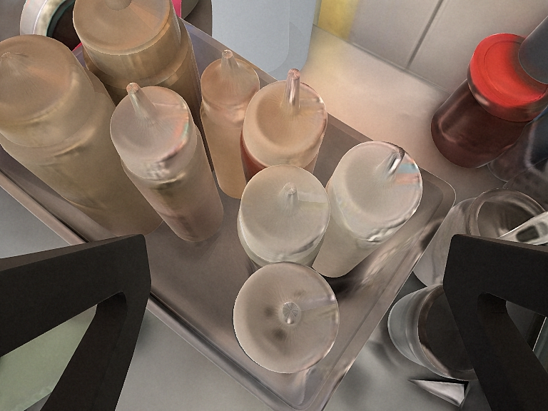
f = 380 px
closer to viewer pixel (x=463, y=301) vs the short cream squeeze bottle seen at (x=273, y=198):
pixel (x=463, y=301)
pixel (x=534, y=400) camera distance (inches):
2.5
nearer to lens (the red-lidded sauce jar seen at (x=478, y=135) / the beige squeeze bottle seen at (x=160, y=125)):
beige squeeze bottle
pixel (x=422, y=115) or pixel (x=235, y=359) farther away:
pixel (x=422, y=115)
